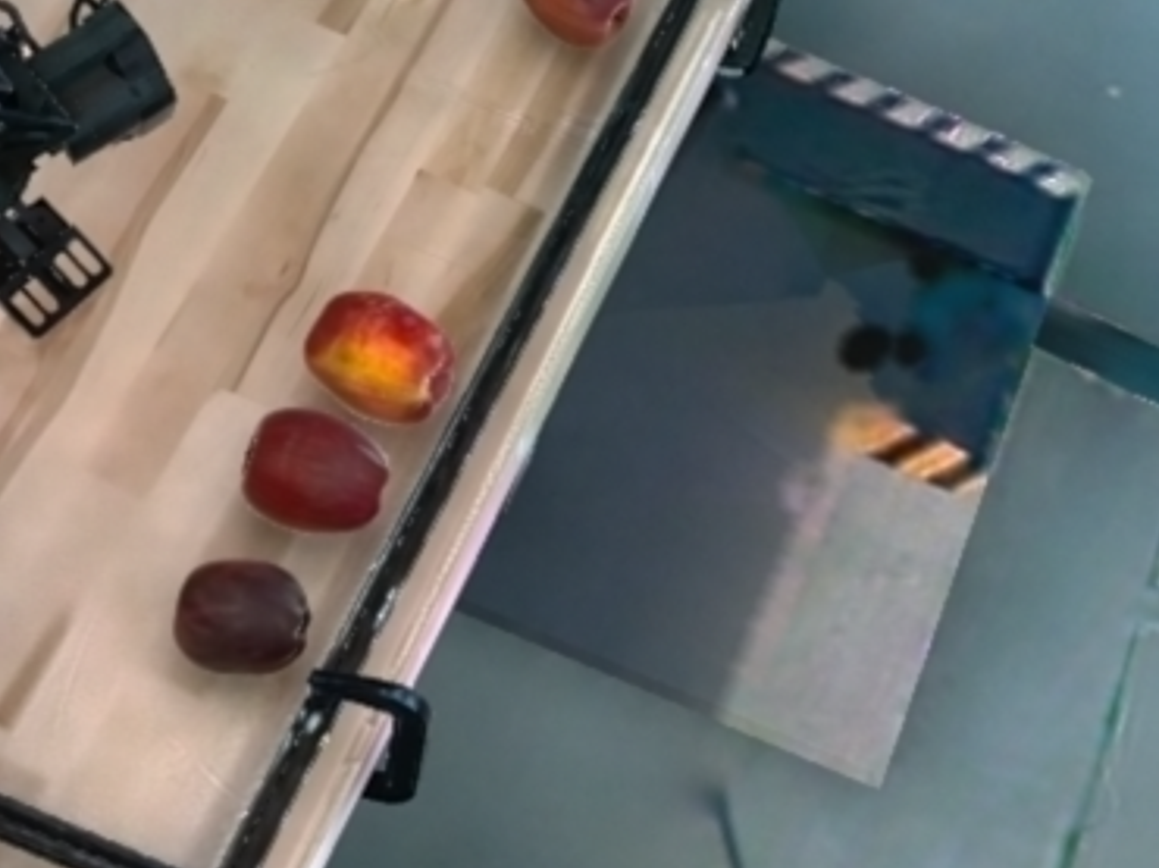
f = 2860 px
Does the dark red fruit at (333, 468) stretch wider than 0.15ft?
Yep.
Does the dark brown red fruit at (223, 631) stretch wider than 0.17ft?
Yep.
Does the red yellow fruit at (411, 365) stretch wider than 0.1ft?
Yep.
